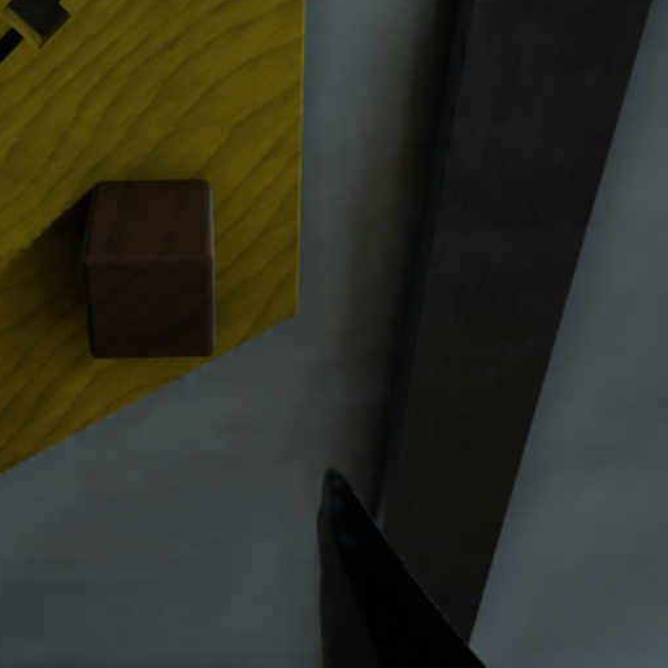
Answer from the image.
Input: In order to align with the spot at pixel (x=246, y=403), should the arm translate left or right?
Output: right
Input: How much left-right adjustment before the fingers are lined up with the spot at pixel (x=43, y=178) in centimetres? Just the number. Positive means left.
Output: 1.5
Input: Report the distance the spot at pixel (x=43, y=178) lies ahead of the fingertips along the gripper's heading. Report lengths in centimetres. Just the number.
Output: 6.7
